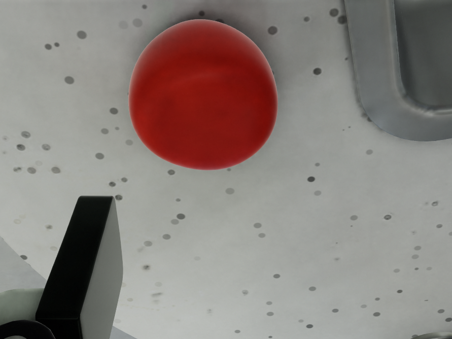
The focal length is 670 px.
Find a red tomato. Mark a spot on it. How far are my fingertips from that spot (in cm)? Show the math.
Where the fingertips would meet: at (305, 203), depth ≈ 14.7 cm
Red tomato: at (186, 73), depth ≈ 19.2 cm
Ahead = object depth - fingertip depth = 19.2 - 14.7 = 4.5 cm
Right of the fingertips ≈ -3.0 cm
Down from the fingertips ≈ -3.6 cm
Straight-line distance = √(ahead² + right² + down²) = √(4.5² + (-3.0)² + (-3.6)²) = 6.5 cm
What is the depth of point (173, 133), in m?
0.20
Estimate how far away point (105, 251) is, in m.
0.12
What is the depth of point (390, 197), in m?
0.28
